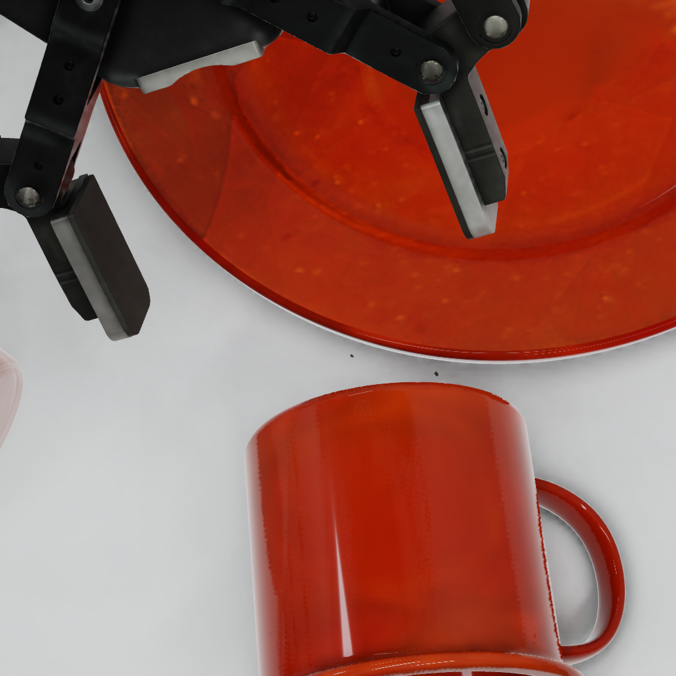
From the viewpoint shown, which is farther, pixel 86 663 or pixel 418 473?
pixel 86 663

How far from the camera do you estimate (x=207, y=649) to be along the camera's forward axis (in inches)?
23.29

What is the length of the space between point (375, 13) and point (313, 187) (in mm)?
180

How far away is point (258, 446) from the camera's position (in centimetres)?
54.6

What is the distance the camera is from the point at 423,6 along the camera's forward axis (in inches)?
18.06

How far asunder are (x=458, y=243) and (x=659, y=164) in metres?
0.066

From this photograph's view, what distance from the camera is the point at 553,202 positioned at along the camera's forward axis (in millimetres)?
611

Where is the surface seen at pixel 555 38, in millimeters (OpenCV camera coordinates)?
(68, -94, 629)

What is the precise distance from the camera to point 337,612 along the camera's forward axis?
0.508m

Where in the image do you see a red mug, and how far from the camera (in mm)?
(393, 482), 518 mm

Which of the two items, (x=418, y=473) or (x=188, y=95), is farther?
(x=188, y=95)

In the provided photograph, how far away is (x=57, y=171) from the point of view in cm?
47.1

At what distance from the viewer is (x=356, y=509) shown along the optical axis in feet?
1.696

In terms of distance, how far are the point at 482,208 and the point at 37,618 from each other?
0.214 metres

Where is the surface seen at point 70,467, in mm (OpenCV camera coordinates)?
(-81, 40, 614)

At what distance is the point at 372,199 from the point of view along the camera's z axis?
61.7 centimetres

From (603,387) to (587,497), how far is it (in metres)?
0.035

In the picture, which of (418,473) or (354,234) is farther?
(354,234)
